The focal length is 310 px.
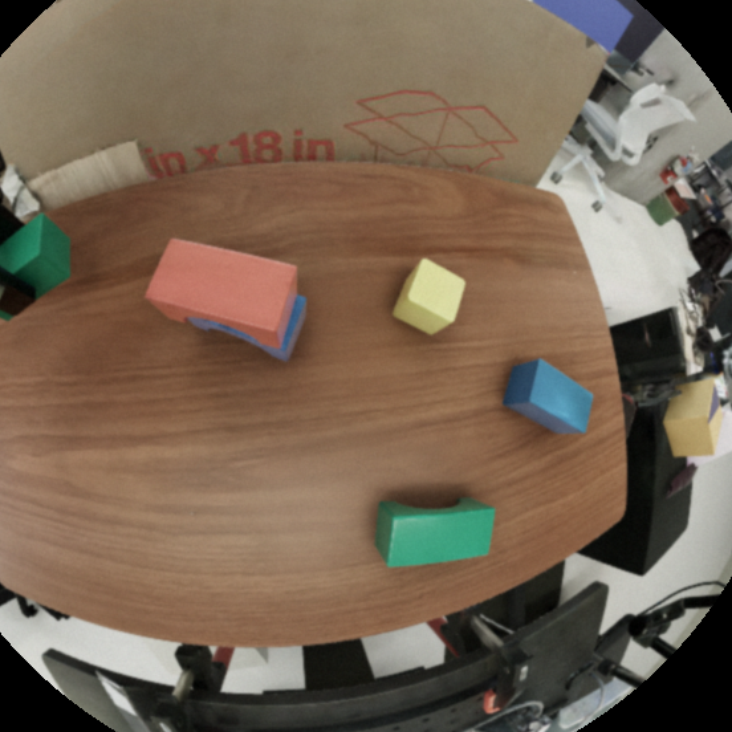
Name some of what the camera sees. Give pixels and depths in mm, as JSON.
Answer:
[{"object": "blue block", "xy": [533, 397], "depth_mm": 165}, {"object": "green rectangular block", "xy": [40, 257], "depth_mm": 78}, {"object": "green arch block", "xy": [438, 539], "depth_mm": 140}, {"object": "yellow cube", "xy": [422, 297], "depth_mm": 158}]

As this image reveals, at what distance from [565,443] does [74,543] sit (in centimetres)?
35.8

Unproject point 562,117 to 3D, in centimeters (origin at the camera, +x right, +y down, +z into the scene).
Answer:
(18.5, -21.8, 17.5)

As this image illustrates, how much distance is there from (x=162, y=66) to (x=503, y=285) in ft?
0.951

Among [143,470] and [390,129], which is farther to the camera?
[390,129]

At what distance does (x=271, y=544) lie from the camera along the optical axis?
5.90 inches

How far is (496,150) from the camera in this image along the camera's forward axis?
0.713 ft

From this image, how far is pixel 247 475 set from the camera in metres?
0.154

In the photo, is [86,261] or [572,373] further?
[572,373]

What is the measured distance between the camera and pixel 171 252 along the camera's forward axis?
106 mm

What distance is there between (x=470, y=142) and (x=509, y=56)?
0.295 ft

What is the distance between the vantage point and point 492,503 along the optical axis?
7.10 inches

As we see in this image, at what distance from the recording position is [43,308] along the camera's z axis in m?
0.134

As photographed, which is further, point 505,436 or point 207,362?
point 505,436

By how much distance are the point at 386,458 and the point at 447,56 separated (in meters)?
0.274

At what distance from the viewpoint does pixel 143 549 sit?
0.131 meters

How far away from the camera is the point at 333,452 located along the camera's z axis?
166mm

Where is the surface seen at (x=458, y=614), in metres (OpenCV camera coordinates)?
(0.092, 0.240, 0.224)
